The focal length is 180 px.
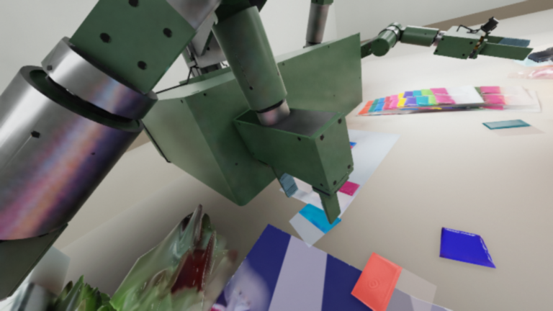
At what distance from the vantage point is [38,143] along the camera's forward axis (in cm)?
9.4

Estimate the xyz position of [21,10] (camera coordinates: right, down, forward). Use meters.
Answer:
(-1.017, -0.578, 0.733)

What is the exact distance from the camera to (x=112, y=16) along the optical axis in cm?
9.7

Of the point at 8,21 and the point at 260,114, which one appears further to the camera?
the point at 8,21

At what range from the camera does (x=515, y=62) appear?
0.66 meters

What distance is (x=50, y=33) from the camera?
791 mm

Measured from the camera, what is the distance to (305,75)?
36.4 centimetres

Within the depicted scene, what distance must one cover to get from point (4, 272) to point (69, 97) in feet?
0.44

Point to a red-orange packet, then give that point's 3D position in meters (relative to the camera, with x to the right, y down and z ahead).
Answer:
(390, 279), at (0.132, 0.144, 0.213)

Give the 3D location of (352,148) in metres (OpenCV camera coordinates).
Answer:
(0.195, -0.018, 0.471)

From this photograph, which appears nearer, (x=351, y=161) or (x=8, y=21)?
(x=351, y=161)

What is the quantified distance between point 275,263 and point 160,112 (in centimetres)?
32.7

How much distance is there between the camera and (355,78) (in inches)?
20.41

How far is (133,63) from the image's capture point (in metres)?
0.11

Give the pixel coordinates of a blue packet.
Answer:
(454, 248)

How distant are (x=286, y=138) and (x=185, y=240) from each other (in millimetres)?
268

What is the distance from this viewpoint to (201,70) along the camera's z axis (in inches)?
23.17

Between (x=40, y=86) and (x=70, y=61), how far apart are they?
0.95 inches

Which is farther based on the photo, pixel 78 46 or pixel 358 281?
pixel 358 281
